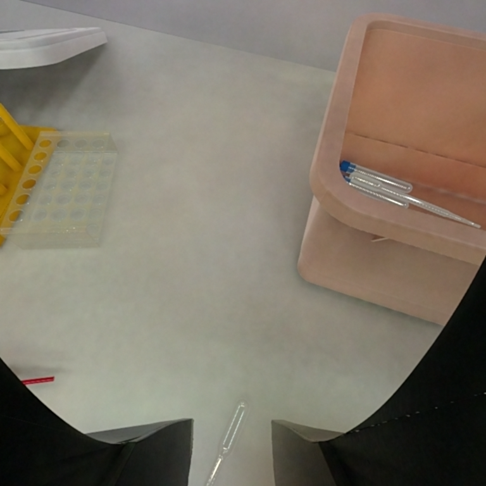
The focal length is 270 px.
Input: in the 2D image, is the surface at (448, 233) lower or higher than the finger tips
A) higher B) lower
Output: A
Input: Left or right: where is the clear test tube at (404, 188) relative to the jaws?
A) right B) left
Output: A
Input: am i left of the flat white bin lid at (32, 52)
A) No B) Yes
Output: A
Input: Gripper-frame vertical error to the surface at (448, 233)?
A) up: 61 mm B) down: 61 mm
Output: A
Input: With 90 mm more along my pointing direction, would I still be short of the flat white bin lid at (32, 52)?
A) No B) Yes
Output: B
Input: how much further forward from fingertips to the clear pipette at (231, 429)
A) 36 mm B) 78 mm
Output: B
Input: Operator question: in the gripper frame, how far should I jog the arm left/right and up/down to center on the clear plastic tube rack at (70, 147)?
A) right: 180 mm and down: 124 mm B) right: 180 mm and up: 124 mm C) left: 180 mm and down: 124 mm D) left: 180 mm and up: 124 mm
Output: D
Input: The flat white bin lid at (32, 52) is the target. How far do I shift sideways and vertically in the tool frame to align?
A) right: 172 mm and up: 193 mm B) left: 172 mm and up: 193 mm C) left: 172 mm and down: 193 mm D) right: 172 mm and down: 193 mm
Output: B
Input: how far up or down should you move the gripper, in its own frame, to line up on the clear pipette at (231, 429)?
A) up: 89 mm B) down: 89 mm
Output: B
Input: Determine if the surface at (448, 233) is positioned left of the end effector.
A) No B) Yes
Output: A
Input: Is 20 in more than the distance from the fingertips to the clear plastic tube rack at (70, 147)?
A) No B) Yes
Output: B
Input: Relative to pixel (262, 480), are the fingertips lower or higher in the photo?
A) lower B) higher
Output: B
